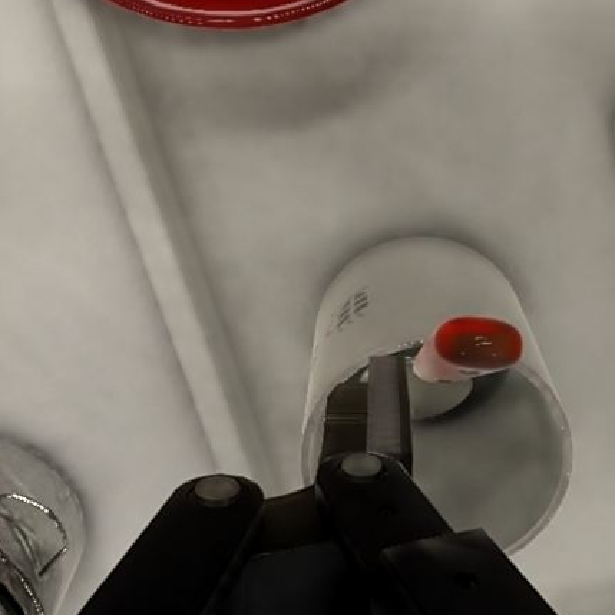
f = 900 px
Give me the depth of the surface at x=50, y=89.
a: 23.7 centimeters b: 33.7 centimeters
b
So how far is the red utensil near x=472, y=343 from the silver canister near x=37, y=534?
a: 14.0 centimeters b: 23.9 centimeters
b
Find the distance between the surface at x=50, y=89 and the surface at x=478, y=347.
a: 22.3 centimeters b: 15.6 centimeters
a
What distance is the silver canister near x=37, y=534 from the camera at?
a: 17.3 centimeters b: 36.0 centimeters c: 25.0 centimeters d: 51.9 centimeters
b
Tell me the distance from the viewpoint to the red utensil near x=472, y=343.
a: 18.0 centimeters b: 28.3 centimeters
a
